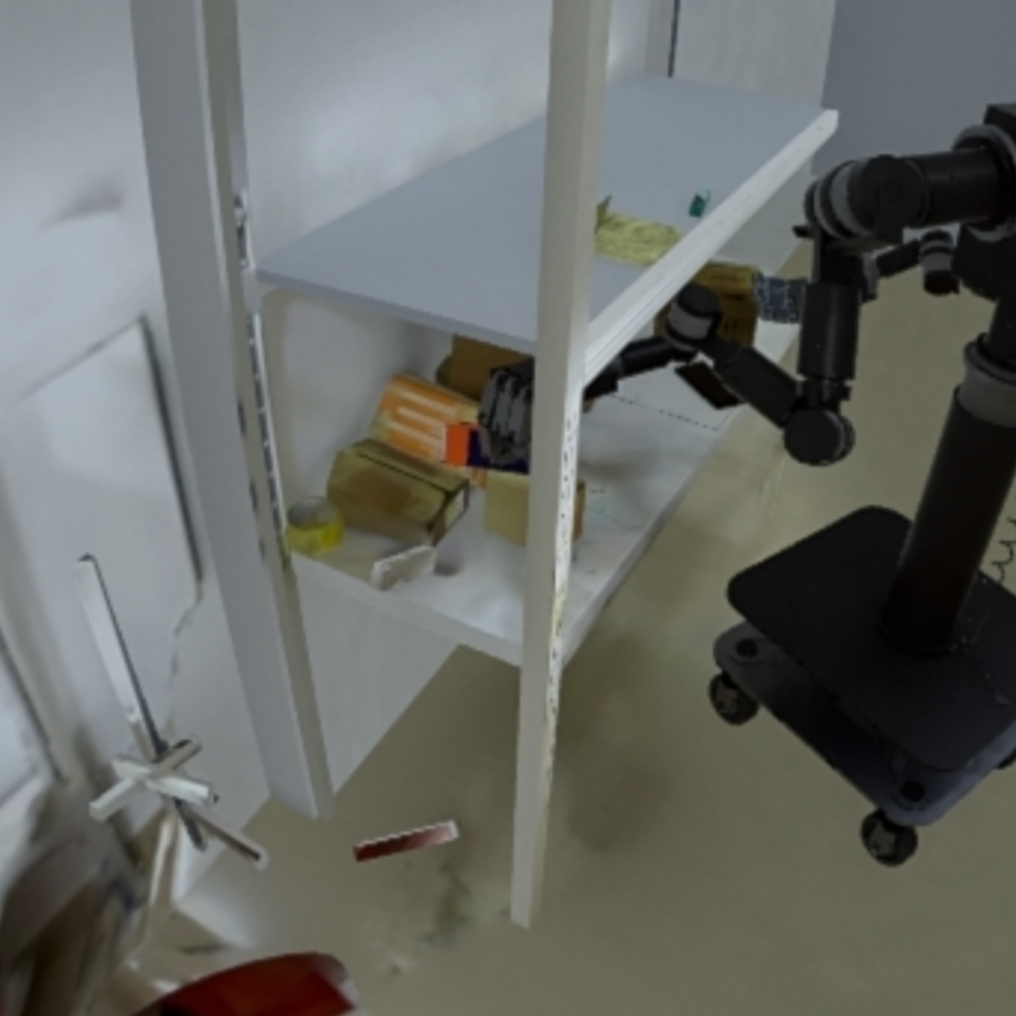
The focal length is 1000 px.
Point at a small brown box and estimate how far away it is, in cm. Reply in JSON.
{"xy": [375, 479], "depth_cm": 156.6}
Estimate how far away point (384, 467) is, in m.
1.58
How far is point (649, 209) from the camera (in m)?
1.48
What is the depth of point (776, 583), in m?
2.03
